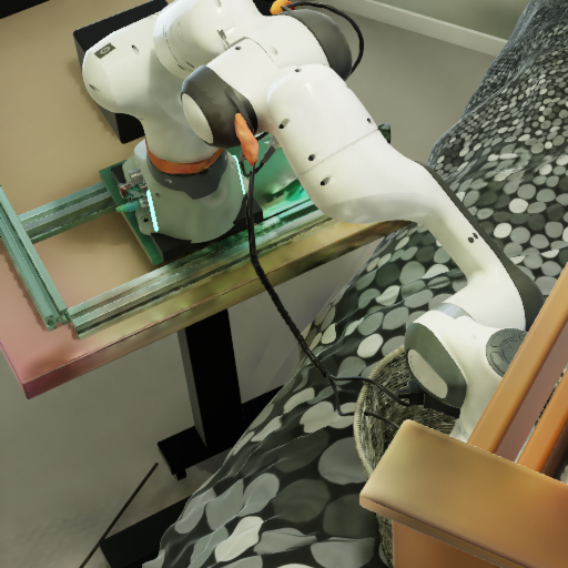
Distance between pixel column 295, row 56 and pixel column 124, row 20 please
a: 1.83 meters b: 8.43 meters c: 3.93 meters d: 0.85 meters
d
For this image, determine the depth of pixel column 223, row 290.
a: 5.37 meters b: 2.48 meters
b
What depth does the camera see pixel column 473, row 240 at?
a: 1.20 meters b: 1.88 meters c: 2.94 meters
b
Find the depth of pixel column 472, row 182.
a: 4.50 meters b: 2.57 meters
b
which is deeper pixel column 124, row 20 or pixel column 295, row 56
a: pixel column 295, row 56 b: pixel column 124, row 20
b
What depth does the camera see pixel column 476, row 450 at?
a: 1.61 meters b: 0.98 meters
b
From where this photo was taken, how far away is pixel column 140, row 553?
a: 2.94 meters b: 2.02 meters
a
